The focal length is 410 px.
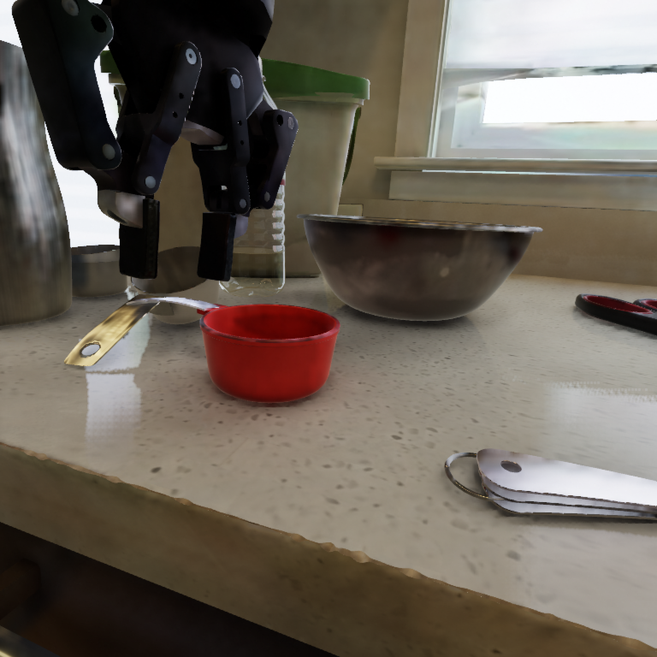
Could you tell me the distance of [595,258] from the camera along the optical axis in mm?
605

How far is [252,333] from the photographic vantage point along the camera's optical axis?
21.5cm

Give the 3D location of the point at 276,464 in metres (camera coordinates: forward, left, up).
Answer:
(0.133, 0.017, -0.044)

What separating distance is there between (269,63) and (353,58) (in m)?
0.343

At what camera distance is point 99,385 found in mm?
183

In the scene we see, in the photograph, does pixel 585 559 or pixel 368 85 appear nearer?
pixel 585 559

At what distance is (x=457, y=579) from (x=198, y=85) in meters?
0.216

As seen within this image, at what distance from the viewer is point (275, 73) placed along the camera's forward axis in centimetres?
39.2

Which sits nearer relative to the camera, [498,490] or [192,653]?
[498,490]

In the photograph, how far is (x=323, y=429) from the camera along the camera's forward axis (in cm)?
15.6

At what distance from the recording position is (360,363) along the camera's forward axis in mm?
227

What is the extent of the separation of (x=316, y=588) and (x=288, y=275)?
15.78 inches

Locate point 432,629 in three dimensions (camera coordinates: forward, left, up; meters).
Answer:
(0.097, -0.025, -0.072)

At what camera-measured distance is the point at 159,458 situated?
13.3cm

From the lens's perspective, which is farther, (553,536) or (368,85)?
(368,85)

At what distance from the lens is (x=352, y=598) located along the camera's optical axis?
10.3cm

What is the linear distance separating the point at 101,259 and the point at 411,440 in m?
0.303
